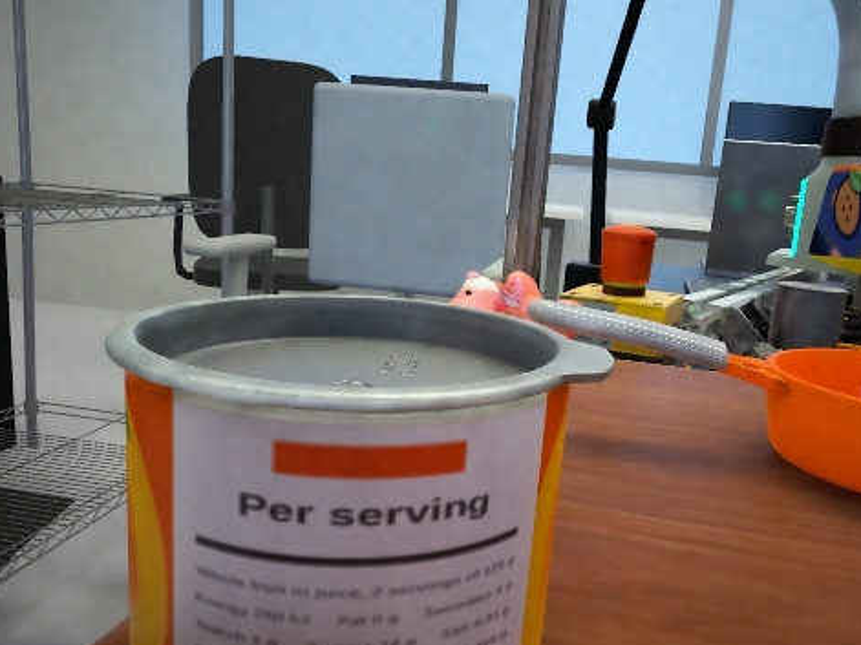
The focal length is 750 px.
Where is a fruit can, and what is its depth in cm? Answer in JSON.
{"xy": [437, 340], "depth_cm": 13.9}
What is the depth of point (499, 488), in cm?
9.0
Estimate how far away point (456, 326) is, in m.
0.14
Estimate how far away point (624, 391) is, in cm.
30.3
